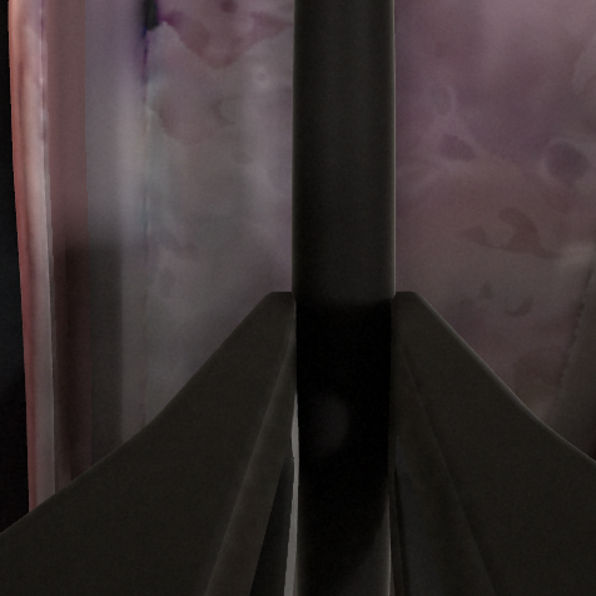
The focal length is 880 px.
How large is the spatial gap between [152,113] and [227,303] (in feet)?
0.086

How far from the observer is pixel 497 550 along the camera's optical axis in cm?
4.3

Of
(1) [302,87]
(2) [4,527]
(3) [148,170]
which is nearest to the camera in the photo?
(1) [302,87]

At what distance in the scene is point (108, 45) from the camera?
100 mm

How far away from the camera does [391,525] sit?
0.286 feet

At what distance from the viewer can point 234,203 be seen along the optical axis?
4.23 inches

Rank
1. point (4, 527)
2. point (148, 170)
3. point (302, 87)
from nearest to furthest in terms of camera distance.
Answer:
point (302, 87) < point (148, 170) < point (4, 527)

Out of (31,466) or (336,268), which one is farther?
(31,466)

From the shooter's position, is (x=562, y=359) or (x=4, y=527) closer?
(x=562, y=359)

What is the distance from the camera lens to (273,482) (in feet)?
0.218

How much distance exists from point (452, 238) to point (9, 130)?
5.6 centimetres

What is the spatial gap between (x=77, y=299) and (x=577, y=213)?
64 millimetres

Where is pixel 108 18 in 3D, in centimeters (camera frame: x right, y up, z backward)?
(-2.1, 3.1, -9.8)

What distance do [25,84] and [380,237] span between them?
0.131ft

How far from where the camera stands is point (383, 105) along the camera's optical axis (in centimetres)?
7.7

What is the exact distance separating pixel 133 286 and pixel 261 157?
0.024m

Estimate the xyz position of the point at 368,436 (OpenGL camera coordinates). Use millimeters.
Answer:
(7, -14, -89)

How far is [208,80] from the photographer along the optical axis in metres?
0.101

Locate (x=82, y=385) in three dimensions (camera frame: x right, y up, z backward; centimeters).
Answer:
(-2.9, -1.2, -12.1)

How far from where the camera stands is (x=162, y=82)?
0.101 metres

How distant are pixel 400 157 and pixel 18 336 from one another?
2.27 inches

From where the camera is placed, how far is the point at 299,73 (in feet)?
0.251
